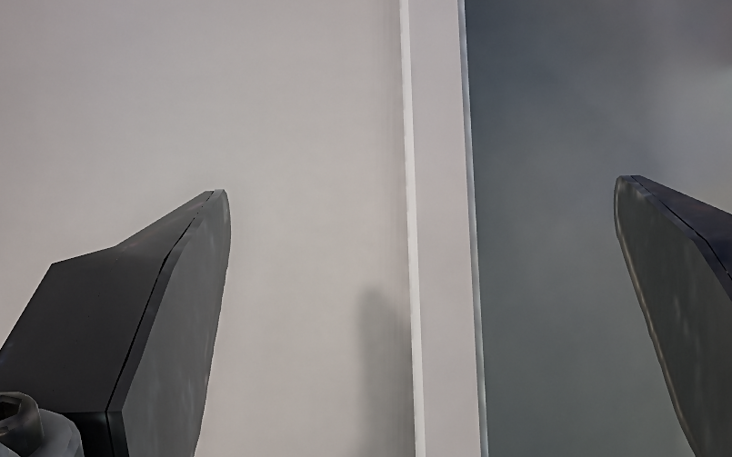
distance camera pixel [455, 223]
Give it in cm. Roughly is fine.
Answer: That's 12 cm.
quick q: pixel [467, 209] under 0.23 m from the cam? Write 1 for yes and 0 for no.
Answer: 1
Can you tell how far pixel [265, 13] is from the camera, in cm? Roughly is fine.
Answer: 20 cm, roughly.
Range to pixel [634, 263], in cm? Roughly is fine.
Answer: About 13 cm.
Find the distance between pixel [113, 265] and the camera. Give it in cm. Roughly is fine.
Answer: Estimated at 10 cm.
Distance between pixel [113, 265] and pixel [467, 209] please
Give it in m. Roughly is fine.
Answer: approx 0.04 m
